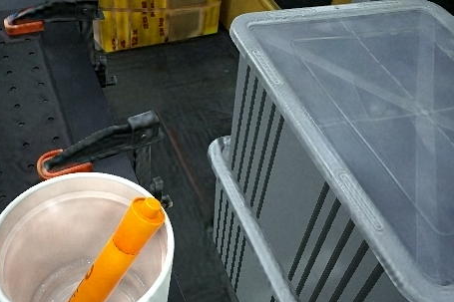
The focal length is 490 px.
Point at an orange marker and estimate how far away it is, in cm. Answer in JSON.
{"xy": [115, 266], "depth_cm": 24.8}
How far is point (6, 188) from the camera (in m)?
0.38
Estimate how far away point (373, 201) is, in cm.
59.5
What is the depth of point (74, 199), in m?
0.27
